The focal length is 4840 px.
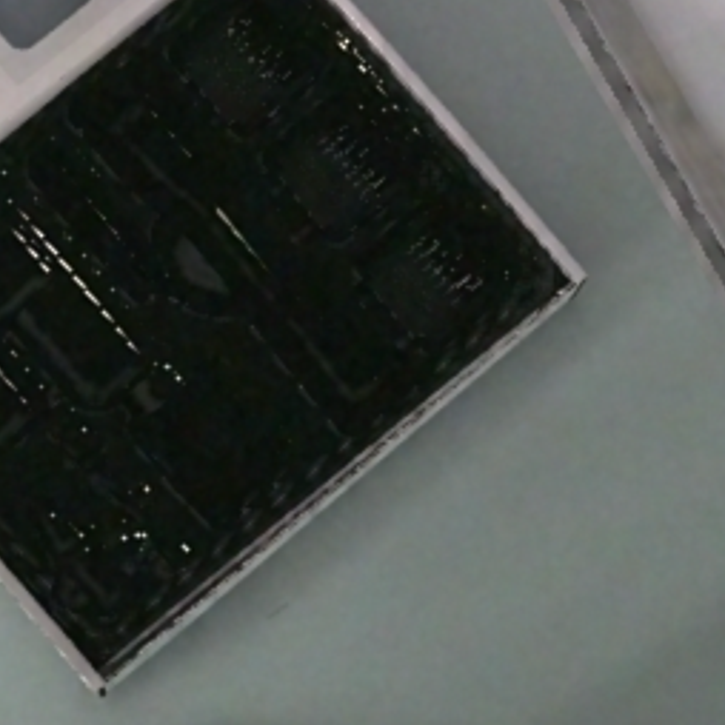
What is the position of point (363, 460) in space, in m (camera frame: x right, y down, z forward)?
(0.001, 0.043, 2.108)

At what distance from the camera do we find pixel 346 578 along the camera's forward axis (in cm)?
210.5

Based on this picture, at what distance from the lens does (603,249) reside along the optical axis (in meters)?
2.127

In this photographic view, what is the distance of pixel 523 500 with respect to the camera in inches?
83.13

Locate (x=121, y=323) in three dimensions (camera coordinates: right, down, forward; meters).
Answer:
(-0.104, -0.017, 2.088)

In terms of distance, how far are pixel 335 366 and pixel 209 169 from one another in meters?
0.102

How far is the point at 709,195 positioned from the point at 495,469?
0.157 meters

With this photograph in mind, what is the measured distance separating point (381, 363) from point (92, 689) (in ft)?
0.630

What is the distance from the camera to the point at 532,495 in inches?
83.15

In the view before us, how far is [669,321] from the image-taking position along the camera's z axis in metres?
2.123

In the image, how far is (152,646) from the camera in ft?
6.712

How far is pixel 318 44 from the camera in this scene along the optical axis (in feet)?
6.823

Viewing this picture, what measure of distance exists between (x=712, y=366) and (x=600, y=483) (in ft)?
0.234

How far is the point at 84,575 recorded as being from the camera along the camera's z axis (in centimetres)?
205.9
